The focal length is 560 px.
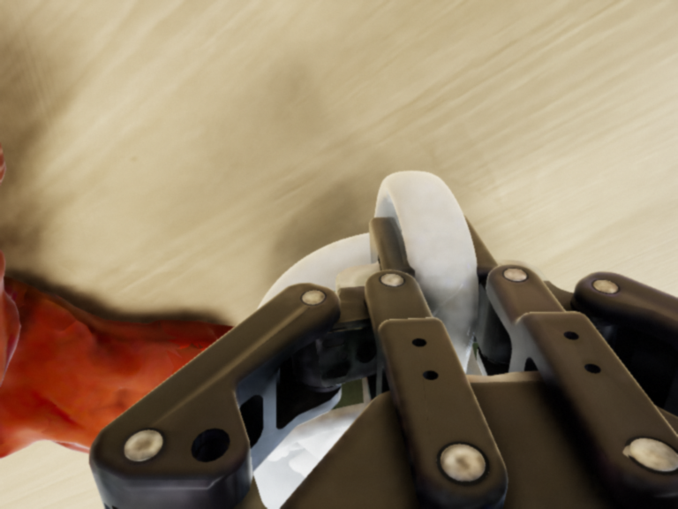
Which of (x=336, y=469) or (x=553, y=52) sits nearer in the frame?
(x=336, y=469)

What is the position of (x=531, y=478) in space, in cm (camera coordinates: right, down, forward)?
(2.7, 3.2, 7.9)

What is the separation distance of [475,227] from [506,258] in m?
0.03

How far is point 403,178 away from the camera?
15.6cm

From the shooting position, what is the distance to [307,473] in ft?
0.66

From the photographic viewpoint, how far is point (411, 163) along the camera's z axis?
21.9cm

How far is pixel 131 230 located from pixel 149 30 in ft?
0.29

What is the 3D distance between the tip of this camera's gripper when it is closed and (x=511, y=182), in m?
0.08

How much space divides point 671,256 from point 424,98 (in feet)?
0.52

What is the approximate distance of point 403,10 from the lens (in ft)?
0.57

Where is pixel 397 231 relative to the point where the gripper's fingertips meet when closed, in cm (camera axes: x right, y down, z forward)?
(-0.7, -0.4, -1.7)

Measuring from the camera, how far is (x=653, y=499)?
0.07m

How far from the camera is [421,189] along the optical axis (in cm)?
14.8

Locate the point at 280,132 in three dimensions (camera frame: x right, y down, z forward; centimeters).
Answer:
(-2.2, -4.5, 20.6)

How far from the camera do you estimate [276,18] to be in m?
0.17

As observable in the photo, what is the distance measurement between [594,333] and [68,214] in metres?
0.20

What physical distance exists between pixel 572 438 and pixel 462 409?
1.9cm

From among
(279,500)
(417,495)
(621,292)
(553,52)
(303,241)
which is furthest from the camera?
(303,241)

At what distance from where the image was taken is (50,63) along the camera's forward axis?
181mm

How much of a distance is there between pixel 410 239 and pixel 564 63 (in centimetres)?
10.1

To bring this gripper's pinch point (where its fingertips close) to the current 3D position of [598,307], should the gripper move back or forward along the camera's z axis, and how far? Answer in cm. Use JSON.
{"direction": "back", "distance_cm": 5.2}

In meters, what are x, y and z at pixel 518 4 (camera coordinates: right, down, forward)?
(0.057, -0.079, 0.176)

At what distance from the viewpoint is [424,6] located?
0.17 meters

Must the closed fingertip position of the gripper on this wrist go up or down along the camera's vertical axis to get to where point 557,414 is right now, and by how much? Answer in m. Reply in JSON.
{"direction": "down", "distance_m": 0.028}

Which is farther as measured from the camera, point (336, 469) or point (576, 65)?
point (576, 65)

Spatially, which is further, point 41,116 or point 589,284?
point 41,116

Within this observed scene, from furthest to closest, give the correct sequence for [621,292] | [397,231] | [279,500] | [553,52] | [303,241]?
[303,241] > [279,500] > [553,52] > [397,231] > [621,292]
